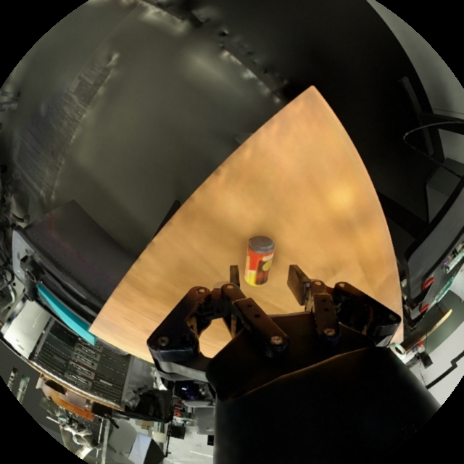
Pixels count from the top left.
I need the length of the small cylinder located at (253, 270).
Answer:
5.5 centimetres
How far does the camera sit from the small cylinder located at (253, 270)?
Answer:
18.7 centimetres
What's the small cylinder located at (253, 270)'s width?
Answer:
2.6 centimetres
